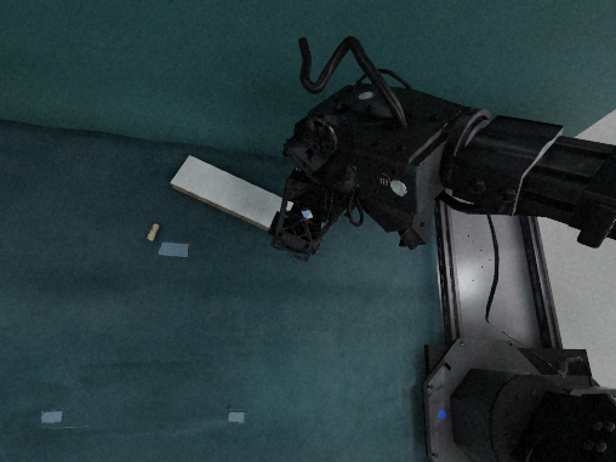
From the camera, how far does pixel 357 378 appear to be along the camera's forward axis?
420 millimetres

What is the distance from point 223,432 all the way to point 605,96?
2.135 feet

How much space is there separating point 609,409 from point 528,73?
372 mm

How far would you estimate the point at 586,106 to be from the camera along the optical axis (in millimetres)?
414

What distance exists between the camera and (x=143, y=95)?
1.493 ft

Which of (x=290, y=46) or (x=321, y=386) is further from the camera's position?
(x=321, y=386)

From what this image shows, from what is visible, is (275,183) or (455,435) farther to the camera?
(275,183)

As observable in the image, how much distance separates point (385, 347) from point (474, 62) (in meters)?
0.383

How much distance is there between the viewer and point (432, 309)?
46.9cm

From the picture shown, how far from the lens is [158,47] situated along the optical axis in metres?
0.388

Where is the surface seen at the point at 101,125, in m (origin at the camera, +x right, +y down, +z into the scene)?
(-0.297, -0.151, 0.486)

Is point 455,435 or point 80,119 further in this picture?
point 80,119

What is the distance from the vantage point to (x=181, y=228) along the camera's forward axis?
46.3 cm

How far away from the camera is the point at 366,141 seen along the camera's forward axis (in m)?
0.180

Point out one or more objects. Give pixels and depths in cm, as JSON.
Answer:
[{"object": "long board", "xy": [210, 178], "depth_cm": 47.8}]

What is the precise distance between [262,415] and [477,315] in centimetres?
35.1

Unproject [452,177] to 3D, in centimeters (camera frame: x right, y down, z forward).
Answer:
(8.2, -3.0, 17.3)

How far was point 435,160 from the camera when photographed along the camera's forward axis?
16.5 cm
